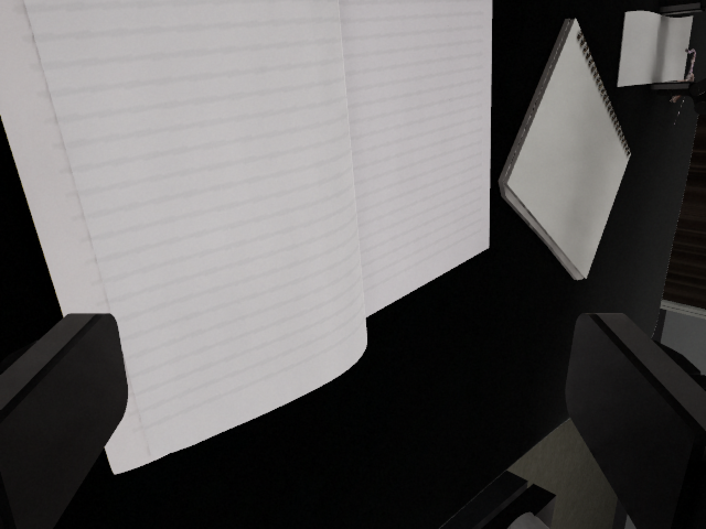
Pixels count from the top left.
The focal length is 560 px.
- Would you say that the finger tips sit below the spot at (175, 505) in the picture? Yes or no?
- No
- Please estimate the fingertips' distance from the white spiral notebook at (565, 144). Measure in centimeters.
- 40.7cm
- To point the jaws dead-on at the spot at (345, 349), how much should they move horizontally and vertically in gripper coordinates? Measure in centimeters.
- Left 0.2cm, down 8.3cm
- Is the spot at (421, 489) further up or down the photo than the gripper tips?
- Down
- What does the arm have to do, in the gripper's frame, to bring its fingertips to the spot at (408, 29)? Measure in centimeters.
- Right 3.1cm, up 6.7cm, forward 22.9cm
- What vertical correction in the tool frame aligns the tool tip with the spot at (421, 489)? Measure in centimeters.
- Down 25.9cm
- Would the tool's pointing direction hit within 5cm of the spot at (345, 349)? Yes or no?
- No
